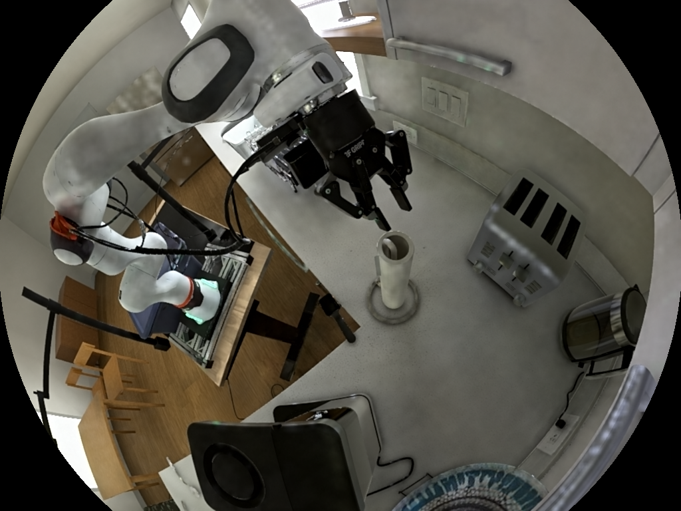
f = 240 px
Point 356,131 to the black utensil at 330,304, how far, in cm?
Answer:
Just about 51 centimeters.
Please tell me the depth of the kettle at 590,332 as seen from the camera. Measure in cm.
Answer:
30 centimeters, roughly.
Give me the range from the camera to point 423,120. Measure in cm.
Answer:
73 centimeters, roughly.
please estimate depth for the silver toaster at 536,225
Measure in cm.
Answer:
Approximately 40 centimeters.
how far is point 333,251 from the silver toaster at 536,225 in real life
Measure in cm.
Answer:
Estimated: 57 centimeters.
